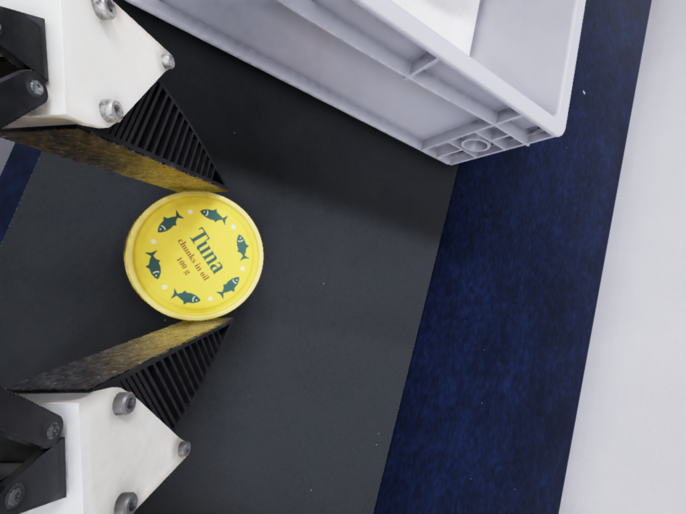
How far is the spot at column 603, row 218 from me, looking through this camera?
51.3 centimeters.
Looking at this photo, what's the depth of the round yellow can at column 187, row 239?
21.8 centimeters.
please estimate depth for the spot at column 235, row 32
26.6 centimeters.
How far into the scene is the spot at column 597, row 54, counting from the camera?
50.9 centimeters.
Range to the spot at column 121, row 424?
12.4 centimeters.
